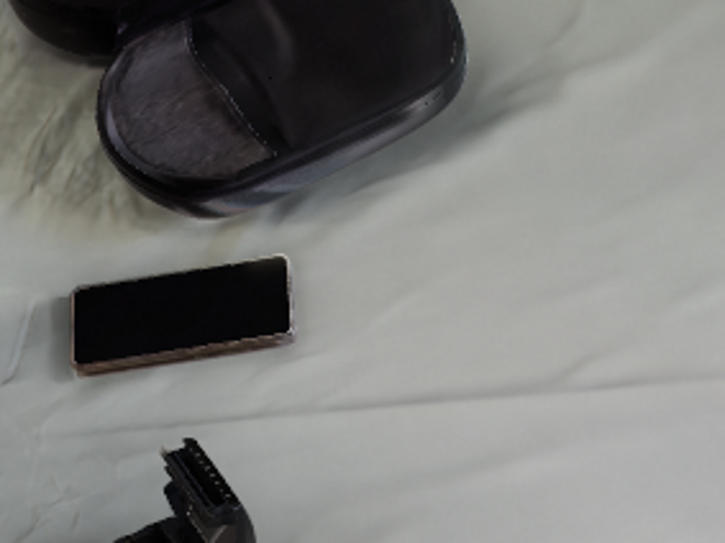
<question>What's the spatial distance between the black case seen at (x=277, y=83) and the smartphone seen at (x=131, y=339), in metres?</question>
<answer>0.26m</answer>
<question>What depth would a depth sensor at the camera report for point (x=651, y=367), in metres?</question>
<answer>1.87m</answer>
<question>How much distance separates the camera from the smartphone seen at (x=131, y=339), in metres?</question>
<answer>1.94m</answer>
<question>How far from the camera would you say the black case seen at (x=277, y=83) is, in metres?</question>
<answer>2.07m</answer>
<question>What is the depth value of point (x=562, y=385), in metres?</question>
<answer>1.87m</answer>
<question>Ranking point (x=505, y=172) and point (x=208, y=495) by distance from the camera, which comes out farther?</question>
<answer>Point (x=505, y=172)</answer>
